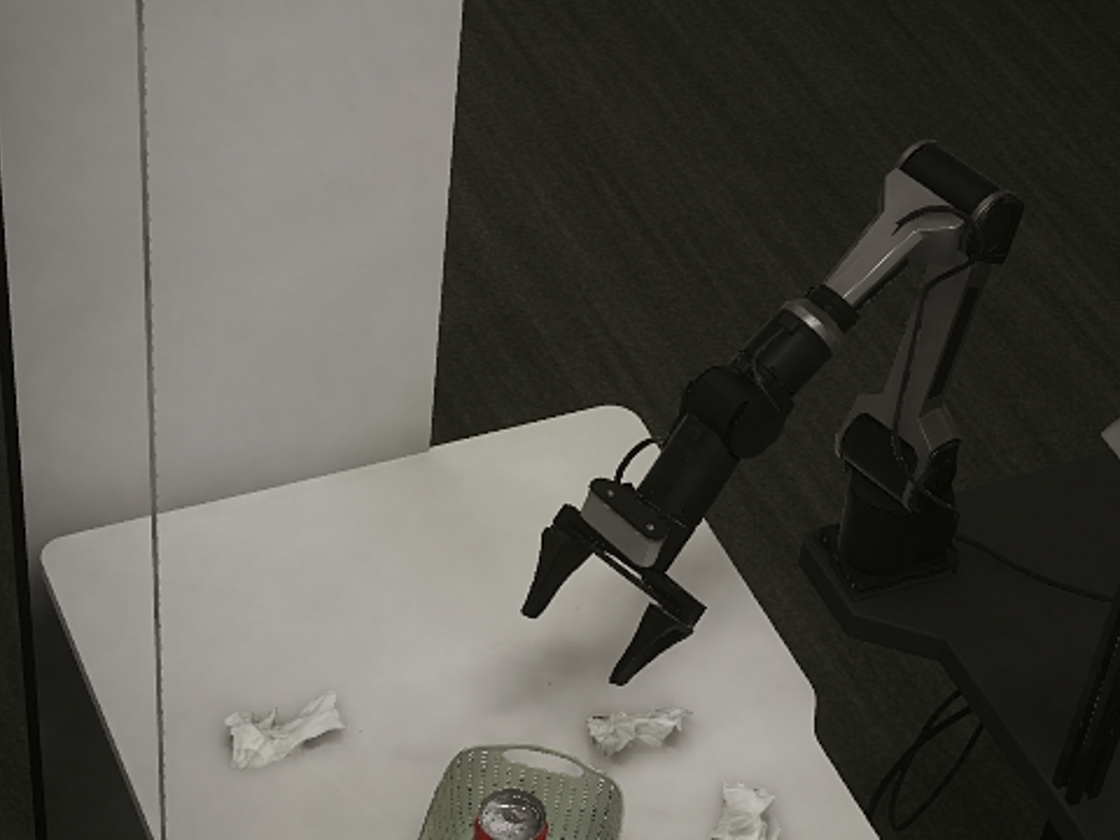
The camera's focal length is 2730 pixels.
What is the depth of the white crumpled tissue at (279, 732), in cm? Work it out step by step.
True span ~ 9.2 cm
Opposite edges: (233, 743), (340, 718)
Span in the image = sqrt((340 - 233)**2 + (743 - 718)**2) = 110 px
Depth = focal length * true span / span in the image = 2730 * 9.2 / 110 = 228.3 cm
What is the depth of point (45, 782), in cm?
270.1
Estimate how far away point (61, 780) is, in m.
2.708
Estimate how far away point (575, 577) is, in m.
2.478
